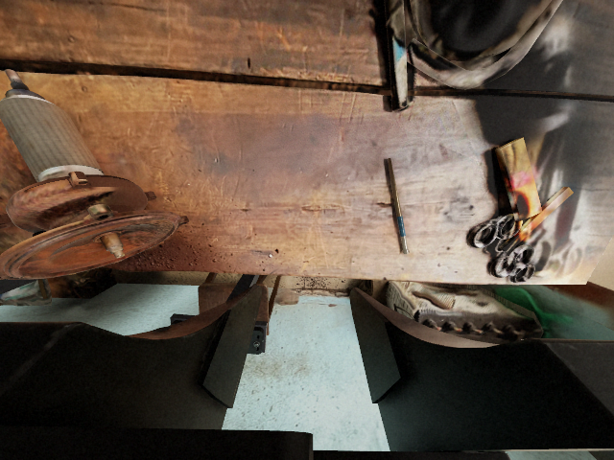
Question: Depth to the rusty pump seen at (55,209), please. I need it in cm.
Answer: 21.6

Question: Quick check: how far is the flat yellow block seen at (520,203) from the rusty pump seen at (55,209)? I need it in cm.
Answer: 69.7

Question: Work out how far the flat yellow block seen at (520,203) is from the camera's viewpoint. I need it in cm.
Answer: 32.5

